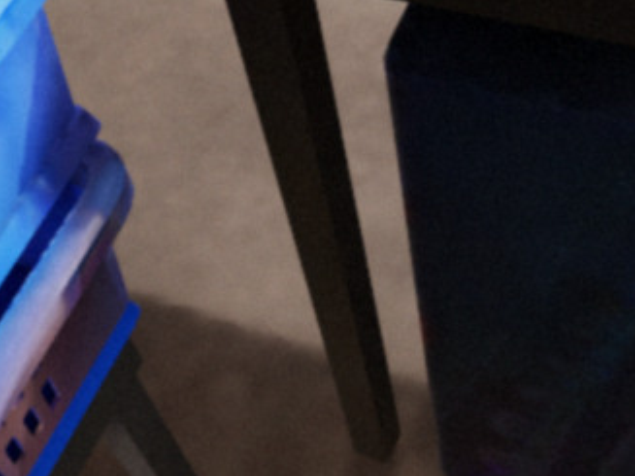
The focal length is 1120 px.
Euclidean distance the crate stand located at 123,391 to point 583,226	32.8 cm
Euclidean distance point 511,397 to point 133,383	46.4 cm
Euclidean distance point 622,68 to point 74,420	37.3 cm
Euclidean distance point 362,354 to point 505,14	47.9 cm
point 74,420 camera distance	54.9 cm
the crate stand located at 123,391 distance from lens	58.9 cm
